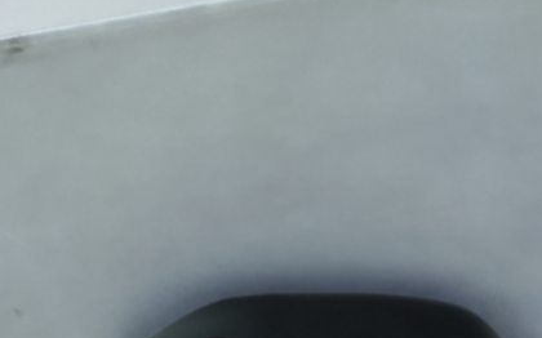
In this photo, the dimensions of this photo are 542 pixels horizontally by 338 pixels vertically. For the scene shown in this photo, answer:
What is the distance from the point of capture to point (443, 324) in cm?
16.8

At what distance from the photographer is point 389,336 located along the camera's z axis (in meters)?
0.163

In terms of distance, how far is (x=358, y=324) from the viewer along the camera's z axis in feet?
0.542

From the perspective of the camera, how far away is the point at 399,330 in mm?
164
